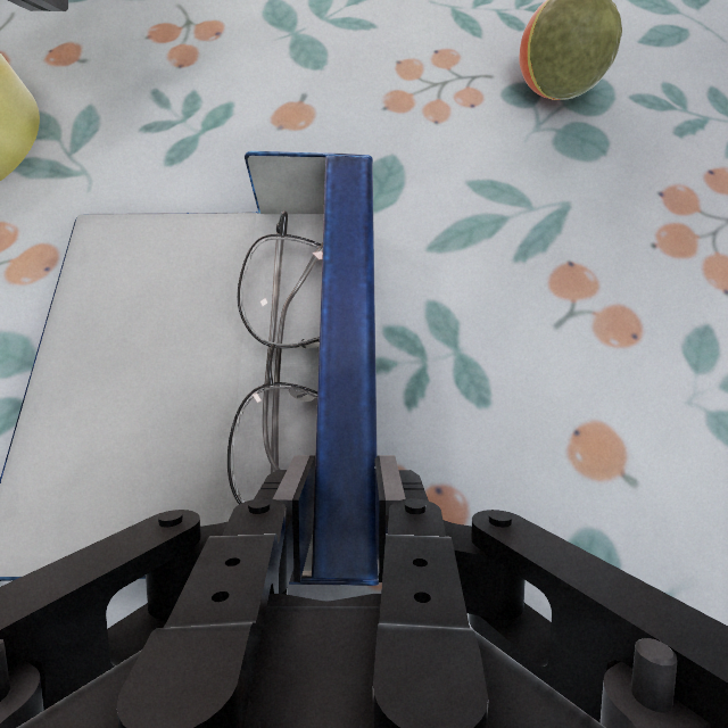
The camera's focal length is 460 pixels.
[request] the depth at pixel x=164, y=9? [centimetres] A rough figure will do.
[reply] 30 cm
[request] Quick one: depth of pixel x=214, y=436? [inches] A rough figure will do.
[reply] 7 in
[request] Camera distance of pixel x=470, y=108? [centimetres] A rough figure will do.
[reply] 27 cm
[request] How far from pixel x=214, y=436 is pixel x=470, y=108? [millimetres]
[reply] 231 mm
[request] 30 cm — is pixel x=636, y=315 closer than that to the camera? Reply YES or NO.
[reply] YES
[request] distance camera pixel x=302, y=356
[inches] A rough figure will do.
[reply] 7 in
